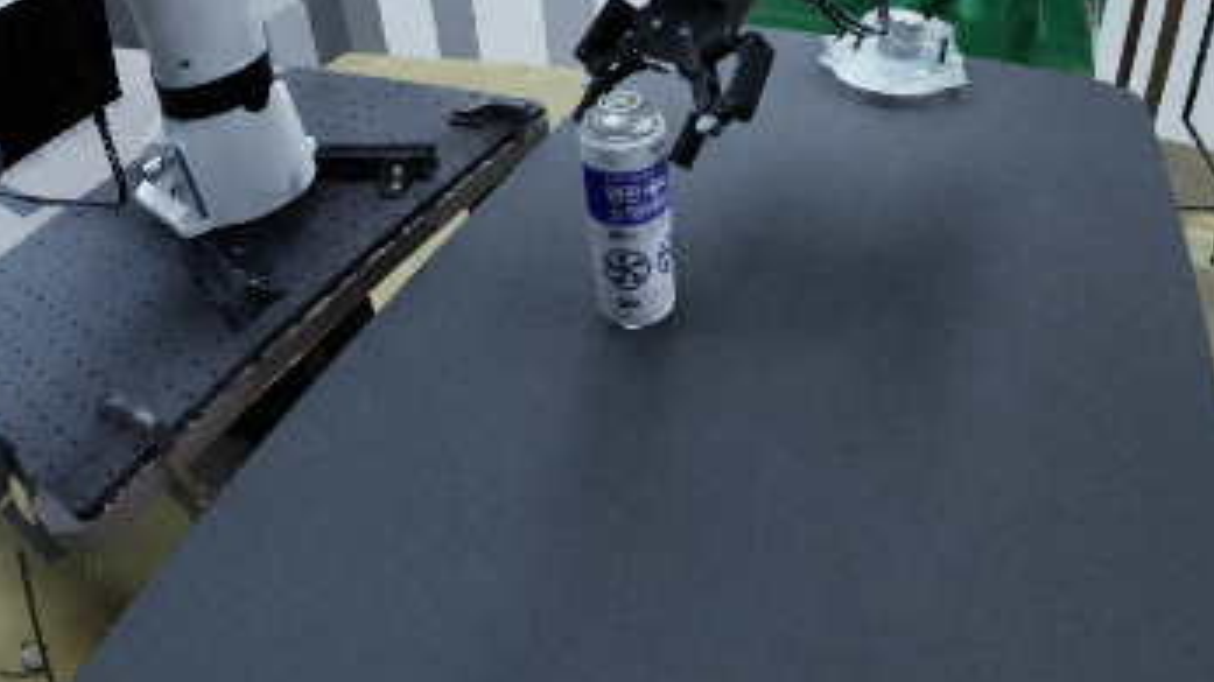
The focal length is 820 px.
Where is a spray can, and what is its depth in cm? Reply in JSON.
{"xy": [641, 218], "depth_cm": 57.5}
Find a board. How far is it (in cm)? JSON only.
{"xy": [946, 82], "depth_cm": 94.1}
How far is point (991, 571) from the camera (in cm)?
45.3
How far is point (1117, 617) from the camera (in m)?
0.417
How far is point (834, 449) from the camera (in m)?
0.537
